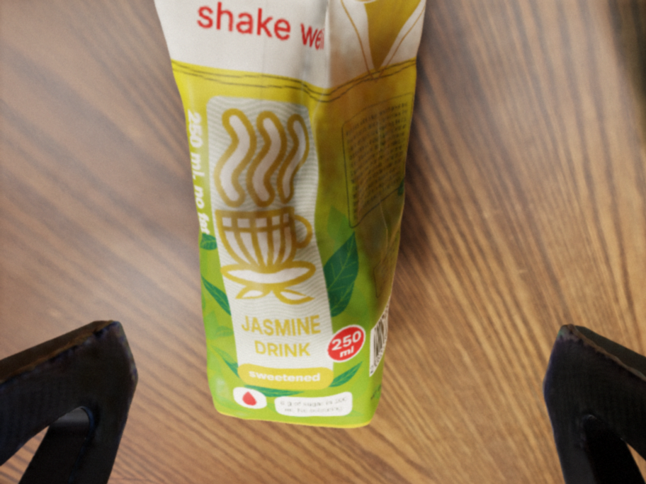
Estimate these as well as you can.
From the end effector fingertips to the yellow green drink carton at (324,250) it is 0.04 m.
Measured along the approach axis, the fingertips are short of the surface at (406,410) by 0.08 m.
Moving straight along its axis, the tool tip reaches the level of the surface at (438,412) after 0.08 m.
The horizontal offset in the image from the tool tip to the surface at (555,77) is 0.06 m to the right.
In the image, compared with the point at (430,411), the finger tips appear higher.
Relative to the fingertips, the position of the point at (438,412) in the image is lower.
